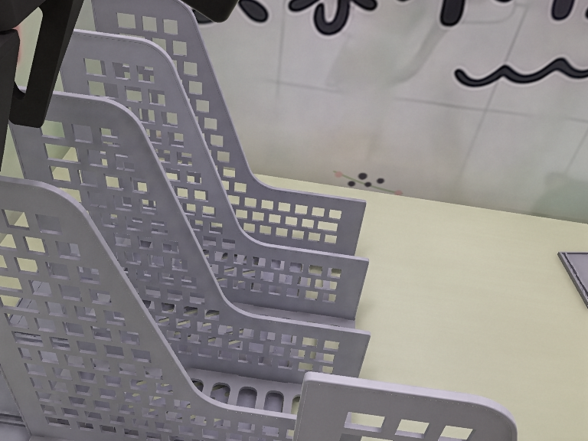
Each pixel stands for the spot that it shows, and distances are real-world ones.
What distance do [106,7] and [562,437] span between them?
52.2cm

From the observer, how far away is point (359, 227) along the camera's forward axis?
582mm

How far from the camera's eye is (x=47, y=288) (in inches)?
22.30

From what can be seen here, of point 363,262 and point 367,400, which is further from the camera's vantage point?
point 363,262

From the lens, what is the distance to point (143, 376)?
37.3cm

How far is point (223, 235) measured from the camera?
0.501 meters

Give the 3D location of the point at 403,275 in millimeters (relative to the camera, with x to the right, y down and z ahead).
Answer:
(119, 59, 626)

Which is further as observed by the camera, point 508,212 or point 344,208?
point 508,212

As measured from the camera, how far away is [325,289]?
1.750 ft

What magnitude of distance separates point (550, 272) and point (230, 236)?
37.6cm

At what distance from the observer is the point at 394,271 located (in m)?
0.629

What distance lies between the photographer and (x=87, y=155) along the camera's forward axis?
35.8cm

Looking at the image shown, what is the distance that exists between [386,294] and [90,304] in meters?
0.348

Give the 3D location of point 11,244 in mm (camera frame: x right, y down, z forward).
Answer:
(-296, 25, 607)

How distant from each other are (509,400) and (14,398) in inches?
16.16

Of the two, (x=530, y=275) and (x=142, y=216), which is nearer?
(x=142, y=216)

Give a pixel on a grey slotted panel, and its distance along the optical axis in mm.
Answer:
(208,381), 495 mm

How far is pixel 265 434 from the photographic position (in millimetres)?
407
